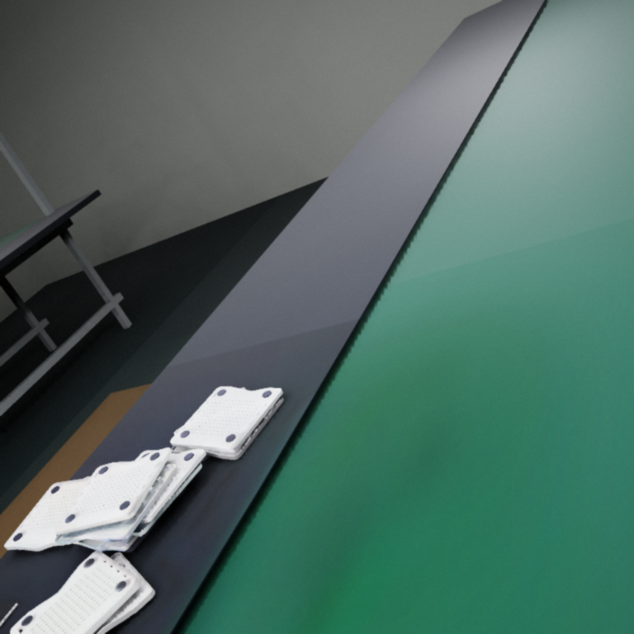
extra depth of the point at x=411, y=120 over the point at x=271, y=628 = 1174 millimeters.
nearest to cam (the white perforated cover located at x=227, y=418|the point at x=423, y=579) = The point at x=423, y=579.
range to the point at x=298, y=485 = 732 millimeters.
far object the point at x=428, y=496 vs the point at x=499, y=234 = The point at x=499, y=234.
